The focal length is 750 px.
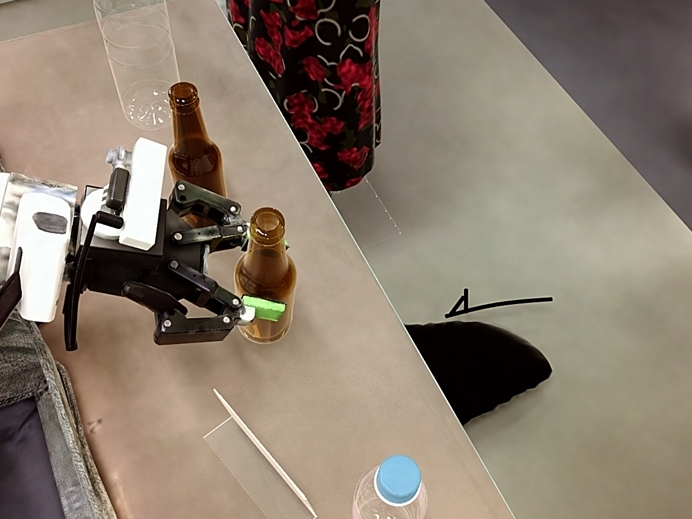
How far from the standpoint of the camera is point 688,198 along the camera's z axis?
200.7cm

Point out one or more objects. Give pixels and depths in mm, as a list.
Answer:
- plastic sign (228, 443): 689 mm
- brown glass bottle (204, 166): 727 mm

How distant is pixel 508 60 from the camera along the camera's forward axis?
2281 millimetres

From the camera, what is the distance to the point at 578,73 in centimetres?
226.2

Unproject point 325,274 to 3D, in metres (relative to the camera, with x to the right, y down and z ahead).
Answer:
(-0.022, 0.016, 0.798)

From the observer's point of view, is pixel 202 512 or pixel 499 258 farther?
pixel 499 258

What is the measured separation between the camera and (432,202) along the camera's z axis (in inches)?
77.20

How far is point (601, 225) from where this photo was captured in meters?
1.944

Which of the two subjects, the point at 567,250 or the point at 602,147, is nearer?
the point at 567,250

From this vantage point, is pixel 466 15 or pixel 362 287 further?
pixel 466 15

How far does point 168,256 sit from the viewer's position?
604 millimetres

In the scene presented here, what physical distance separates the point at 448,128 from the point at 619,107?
20.40 inches

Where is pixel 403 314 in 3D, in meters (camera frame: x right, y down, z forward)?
(0.135, 0.129, 1.770)

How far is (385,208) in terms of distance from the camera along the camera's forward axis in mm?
1945

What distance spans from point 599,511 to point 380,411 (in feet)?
3.339

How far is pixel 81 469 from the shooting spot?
1.887ft

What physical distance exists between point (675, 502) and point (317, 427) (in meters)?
1.152

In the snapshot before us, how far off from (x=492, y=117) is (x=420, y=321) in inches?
27.99
